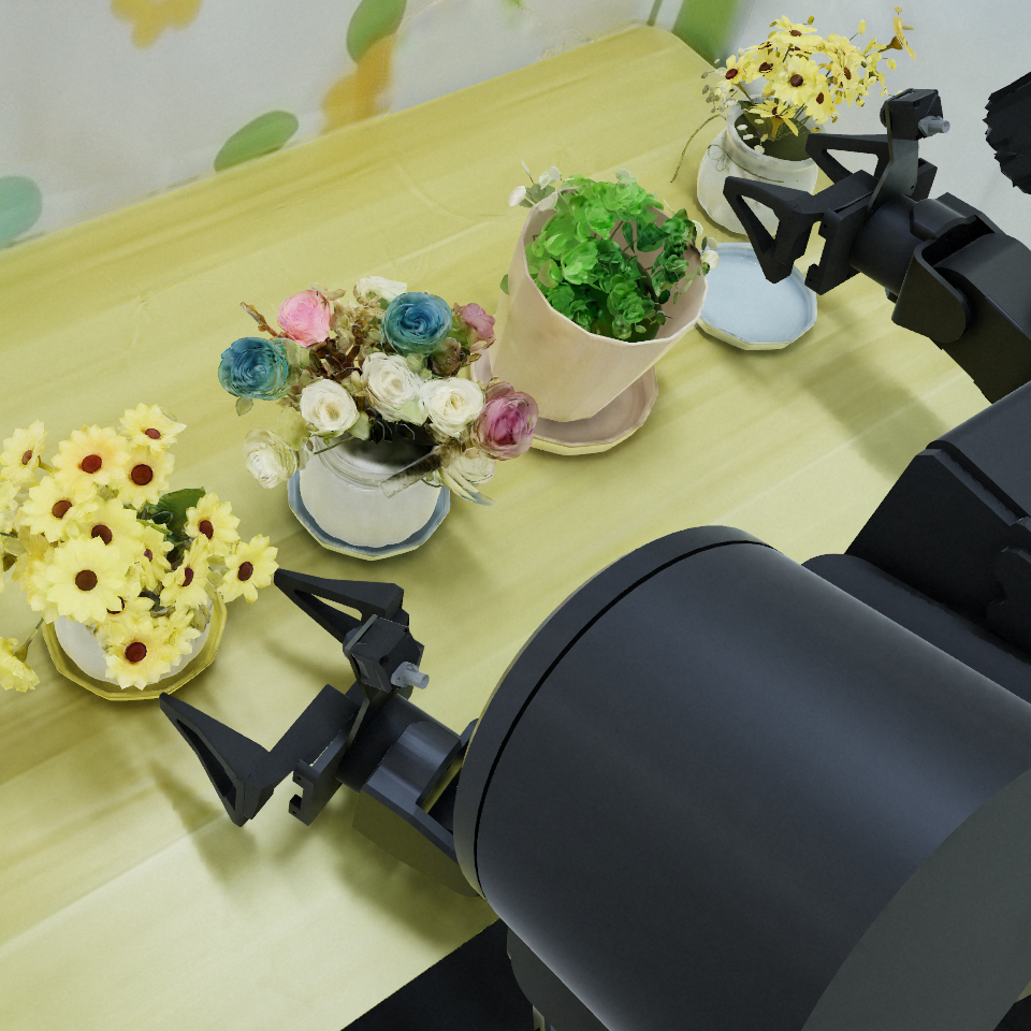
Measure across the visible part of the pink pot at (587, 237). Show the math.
Real size ≈ 17.0 cm
Opposite edges: (588, 417), (622, 168)
Apparent size = sqrt((622 - 588)^2 + (417 - 168)^2) = 251 px
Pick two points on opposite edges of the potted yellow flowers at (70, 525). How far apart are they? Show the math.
Real size ≈ 15.3 cm
Opposite edges: (6, 438), (179, 672)
Apparent size = sqrt((179 - 6)^2 + (672 - 438)^2) = 291 px
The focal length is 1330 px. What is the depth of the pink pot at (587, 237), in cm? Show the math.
Depth = focal length * real size / apparent size = 1330 * 17.0 / 251 = 90.1 cm
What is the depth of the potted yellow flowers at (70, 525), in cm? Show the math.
Depth = focal length * real size / apparent size = 1330 * 15.3 / 291 = 69.9 cm
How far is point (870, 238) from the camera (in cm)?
88.6
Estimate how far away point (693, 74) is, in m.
1.221
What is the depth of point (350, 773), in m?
0.705
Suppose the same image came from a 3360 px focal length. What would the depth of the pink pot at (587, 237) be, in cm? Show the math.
Depth = focal length * real size / apparent size = 3360 * 17.0 / 251 = 227.6 cm
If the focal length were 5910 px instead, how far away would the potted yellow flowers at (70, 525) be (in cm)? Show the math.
Depth = focal length * real size / apparent size = 5910 * 15.3 / 291 = 310.7 cm
